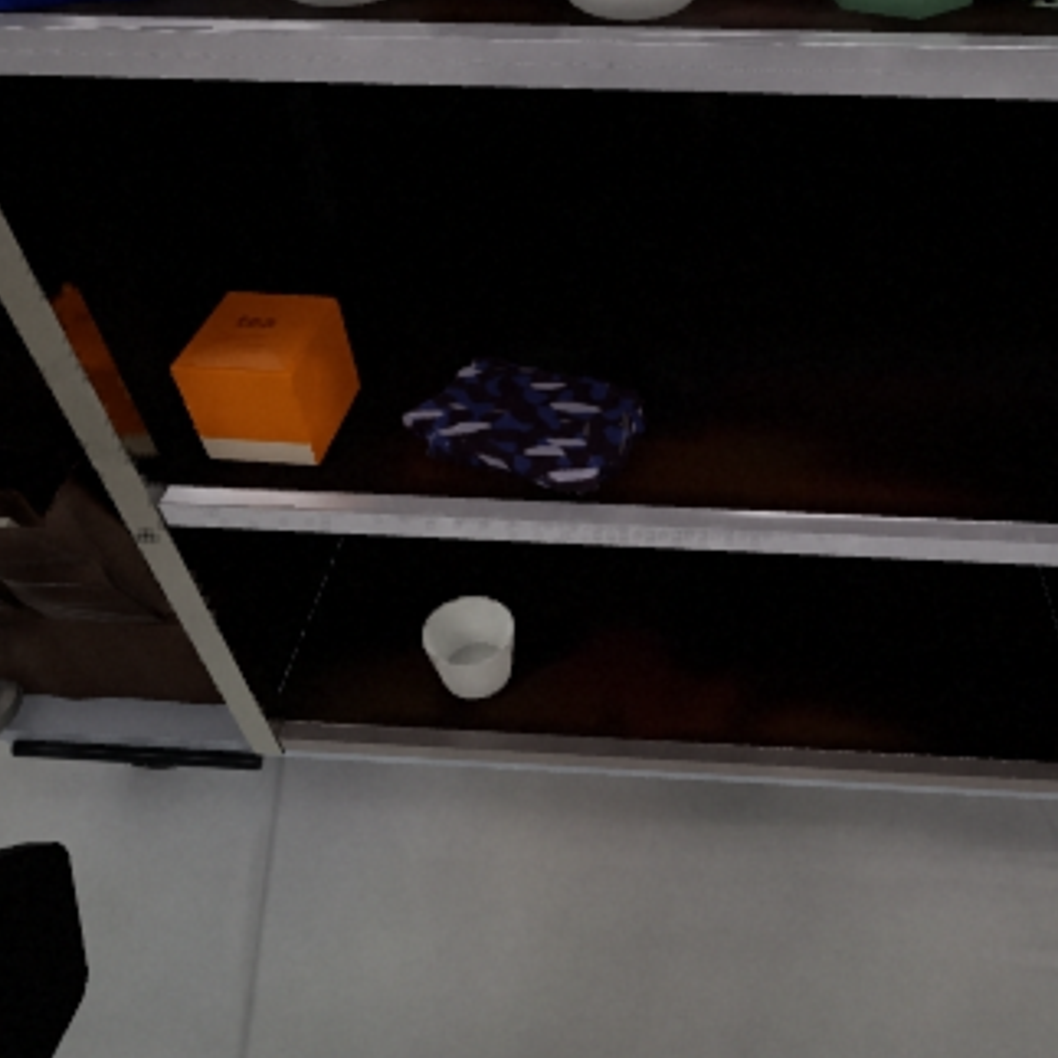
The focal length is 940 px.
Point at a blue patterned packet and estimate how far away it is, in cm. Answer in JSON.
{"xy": [529, 417], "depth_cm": 66.4}
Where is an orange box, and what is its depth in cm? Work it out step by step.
Position in the image: (240, 375)
Edges: (170, 372), (359, 382)
Size in pixels = sqrt((359 - 170)^2 + (382 - 372)^2) = 189 px
Real size: about 13.3 cm
Depth = focal length * real size / size in pixels = 940 * 13.3 / 189 = 66.1 cm
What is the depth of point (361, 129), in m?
0.860
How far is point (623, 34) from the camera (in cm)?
41.3
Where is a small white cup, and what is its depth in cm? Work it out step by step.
Position in the image: (466, 643)
Edges: (468, 596), (468, 697)
Size in pixels = 697 - 596 = 101 px
Real size: about 9.4 cm
Depth = focal length * real size / size in pixels = 940 * 9.4 / 101 = 87.5 cm
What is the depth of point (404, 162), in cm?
87.9
